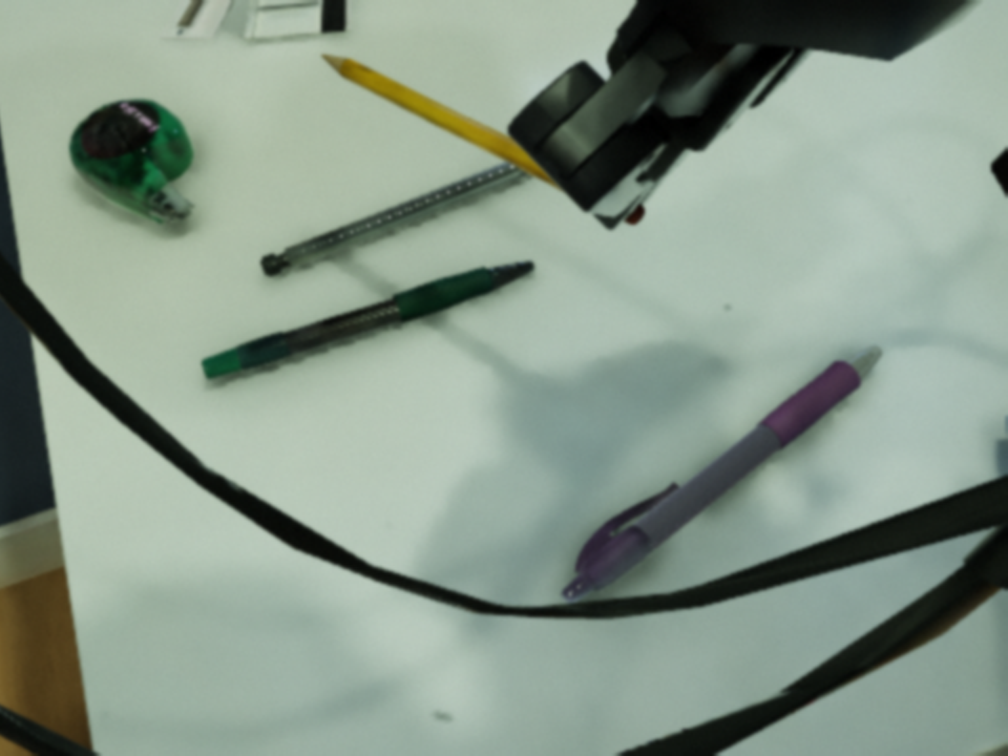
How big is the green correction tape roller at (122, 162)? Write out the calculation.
Actual size ≈ 5.2 cm
Endpoints: (73, 164), (192, 160)
Size in the image = √((192 − 73)² + (164 − 160)²) = 119 px
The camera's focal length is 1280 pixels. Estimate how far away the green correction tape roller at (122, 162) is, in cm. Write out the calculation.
Depth = focal length × actual size / size in the image = 1280 × 5.2 / 119 = 55.9 cm
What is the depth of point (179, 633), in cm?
42.1
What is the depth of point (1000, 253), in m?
0.46
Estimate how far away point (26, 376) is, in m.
1.18
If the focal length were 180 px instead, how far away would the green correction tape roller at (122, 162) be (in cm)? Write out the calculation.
Depth = focal length × actual size / size in the image = 180 × 5.2 / 119 = 7.9 cm
